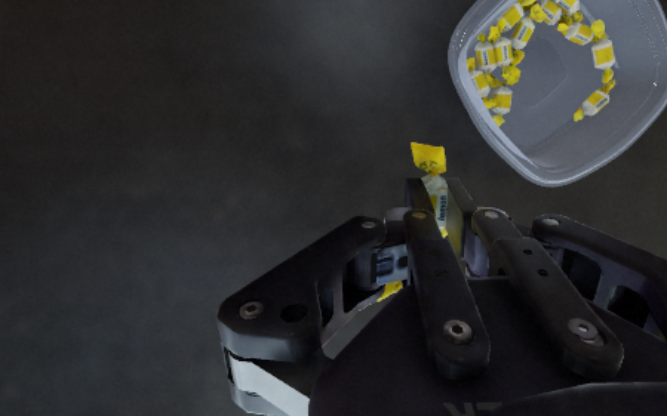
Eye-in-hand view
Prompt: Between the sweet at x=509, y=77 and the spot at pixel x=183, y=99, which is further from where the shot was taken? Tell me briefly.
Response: The spot at pixel x=183, y=99, by depth.

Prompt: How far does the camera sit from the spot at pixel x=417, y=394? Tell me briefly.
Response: Depth: 7cm.

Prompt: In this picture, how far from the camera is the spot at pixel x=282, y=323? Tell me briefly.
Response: Depth: 8cm.

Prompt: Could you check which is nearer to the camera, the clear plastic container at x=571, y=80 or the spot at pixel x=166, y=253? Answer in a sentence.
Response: The clear plastic container at x=571, y=80 is closer.

